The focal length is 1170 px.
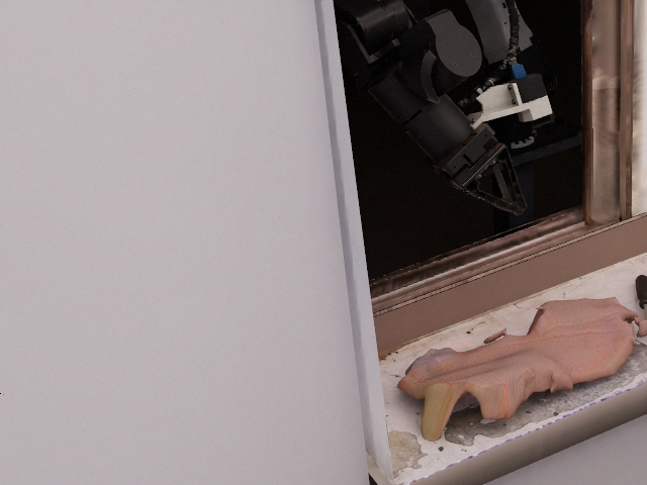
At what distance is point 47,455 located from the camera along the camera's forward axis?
0.985 meters

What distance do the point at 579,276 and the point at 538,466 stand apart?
26.0 cm

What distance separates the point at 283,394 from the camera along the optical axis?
1.071 m

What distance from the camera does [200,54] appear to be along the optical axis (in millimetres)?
896

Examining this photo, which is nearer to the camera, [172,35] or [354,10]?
[172,35]

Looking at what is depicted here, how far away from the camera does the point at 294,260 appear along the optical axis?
101.4 centimetres

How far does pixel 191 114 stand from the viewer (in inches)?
35.97

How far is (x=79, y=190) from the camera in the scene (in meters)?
0.899

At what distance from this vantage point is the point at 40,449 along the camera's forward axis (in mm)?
980

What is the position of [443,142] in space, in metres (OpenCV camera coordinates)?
(0.124, -0.103, 1.212)

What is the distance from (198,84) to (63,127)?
10.9 centimetres

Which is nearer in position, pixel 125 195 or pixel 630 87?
pixel 125 195

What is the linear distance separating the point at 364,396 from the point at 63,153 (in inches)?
16.15

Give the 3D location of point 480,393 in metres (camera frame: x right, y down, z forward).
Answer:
(0.157, 0.151, 1.166)

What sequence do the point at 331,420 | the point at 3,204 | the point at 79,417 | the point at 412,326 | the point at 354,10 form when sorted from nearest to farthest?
1. the point at 3,204
2. the point at 79,417
3. the point at 331,420
4. the point at 354,10
5. the point at 412,326

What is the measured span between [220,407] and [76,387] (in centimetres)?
13.9

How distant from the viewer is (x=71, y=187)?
2.935 ft

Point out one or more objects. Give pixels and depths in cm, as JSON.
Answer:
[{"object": "pinkish cloth", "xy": [573, 332], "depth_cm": 125.3}, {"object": "window track", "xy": [470, 284], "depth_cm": 134.1}]
